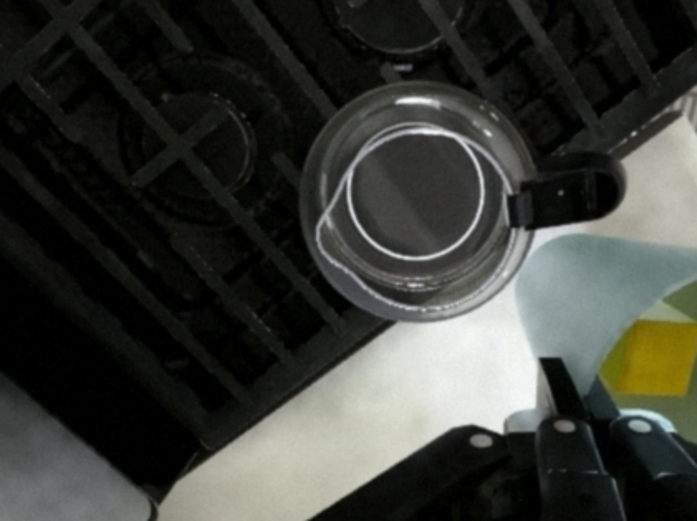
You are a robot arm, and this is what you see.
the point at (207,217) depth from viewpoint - 20.3 inches
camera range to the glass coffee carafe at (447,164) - 16.9 inches
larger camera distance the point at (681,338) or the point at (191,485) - the point at (191,485)
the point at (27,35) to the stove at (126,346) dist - 9.7 inches
